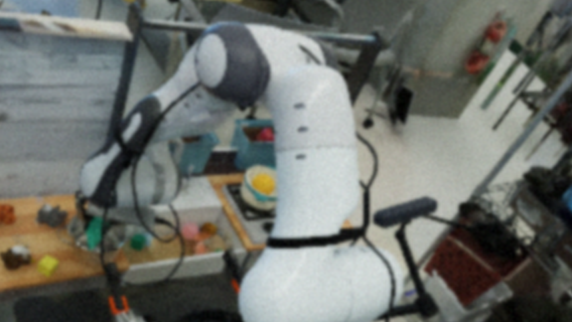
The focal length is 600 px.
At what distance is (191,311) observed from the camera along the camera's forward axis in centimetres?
117.6

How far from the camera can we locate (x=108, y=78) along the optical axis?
1.32 meters

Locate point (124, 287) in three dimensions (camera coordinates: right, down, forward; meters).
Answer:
(-0.319, 0.251, 1.171)

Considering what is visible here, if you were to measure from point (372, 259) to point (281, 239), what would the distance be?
142mm

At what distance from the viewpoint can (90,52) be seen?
125.3cm

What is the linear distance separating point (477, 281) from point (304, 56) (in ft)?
5.24

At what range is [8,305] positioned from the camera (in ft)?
4.22

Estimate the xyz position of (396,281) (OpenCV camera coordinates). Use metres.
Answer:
(0.155, 0.170, 0.822)

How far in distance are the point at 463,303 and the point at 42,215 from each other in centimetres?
155.8

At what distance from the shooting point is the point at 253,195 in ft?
5.36

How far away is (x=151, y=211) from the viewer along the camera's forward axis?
1222mm

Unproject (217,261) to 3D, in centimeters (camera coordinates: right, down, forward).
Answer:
(-17.8, 26.6, 155.2)

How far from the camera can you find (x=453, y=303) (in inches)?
88.01

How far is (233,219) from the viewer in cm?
164.3

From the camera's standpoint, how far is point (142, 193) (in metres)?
1.09
